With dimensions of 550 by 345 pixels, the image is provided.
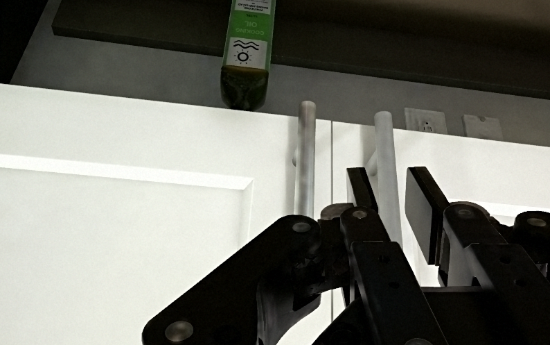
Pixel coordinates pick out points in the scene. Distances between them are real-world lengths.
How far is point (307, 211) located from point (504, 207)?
0.530ft

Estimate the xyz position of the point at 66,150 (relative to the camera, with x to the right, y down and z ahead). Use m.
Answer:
(-0.138, -0.014, 0.283)

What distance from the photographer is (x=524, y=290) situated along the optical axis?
8.5 cm

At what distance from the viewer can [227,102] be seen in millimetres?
628

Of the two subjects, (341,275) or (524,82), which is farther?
(524,82)

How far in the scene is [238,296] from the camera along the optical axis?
96 mm

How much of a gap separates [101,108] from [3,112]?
0.062m

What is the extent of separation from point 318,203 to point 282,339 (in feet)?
0.289

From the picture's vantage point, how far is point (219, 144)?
0.296 metres

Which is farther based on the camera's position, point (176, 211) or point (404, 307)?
point (176, 211)

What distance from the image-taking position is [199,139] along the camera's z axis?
29.6 cm

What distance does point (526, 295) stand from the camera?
84 mm

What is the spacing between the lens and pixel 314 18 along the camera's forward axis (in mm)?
792

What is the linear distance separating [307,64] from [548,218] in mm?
679

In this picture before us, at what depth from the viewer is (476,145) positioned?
319 mm

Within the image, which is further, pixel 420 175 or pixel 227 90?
pixel 227 90

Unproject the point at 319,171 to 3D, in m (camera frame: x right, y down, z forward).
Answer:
(0.032, -0.001, 0.295)

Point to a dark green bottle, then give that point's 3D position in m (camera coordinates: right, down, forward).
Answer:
(244, 74), at (-0.044, -0.145, 0.615)
